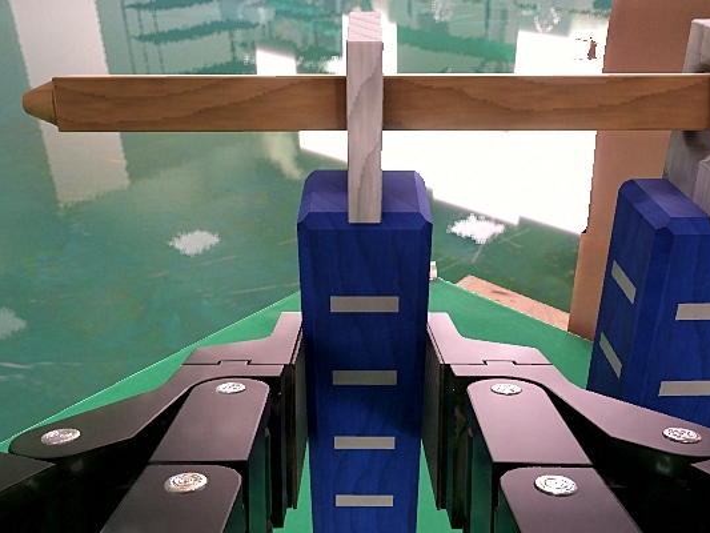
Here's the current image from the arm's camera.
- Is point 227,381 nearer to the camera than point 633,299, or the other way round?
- Point 227,381.
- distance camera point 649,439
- 75 millimeters.
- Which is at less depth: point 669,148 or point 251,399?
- Point 251,399.
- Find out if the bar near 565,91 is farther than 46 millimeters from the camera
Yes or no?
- Yes.
